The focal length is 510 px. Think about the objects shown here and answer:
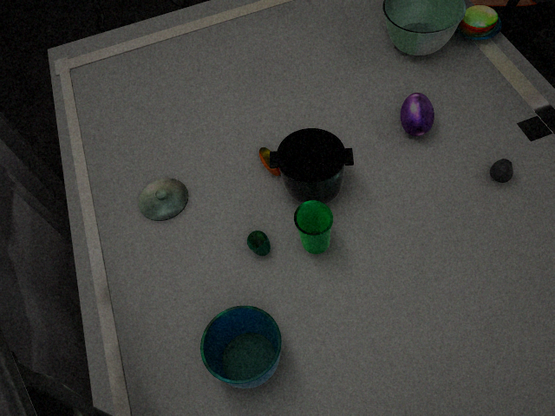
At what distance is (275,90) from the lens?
3.416ft

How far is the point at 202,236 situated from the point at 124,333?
199 millimetres

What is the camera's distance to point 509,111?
3.139 feet

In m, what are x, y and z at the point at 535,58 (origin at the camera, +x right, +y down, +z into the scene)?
(1.055, -0.612, 2.095)

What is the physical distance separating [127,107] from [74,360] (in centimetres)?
50.6

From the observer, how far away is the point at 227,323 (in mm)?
740

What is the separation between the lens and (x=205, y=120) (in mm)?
1015

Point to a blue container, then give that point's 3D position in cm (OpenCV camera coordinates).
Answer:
(246, 334), at (-4.6, 19.0, 77.1)

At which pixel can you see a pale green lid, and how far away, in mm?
[157,205], 905 mm

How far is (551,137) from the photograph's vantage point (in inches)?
36.08

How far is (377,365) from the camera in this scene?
732 mm

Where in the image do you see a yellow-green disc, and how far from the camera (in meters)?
[479, 20], 1.043 meters

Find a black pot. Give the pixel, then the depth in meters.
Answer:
(302, 151), 0.915 meters

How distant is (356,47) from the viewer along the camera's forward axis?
1.087 metres

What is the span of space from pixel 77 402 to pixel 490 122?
821 millimetres

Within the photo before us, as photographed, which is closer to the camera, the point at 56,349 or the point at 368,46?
the point at 56,349

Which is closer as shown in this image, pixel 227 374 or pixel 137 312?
pixel 227 374

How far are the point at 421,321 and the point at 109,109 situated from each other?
0.735m

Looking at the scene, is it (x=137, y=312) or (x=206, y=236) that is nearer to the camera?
(x=137, y=312)

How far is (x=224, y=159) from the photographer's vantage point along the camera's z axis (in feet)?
3.142

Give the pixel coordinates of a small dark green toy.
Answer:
[262,249]

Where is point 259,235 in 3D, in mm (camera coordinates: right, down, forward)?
(-29, 44, 828)

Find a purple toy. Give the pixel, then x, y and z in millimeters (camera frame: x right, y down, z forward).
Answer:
(413, 122), at (240, -151, 907)
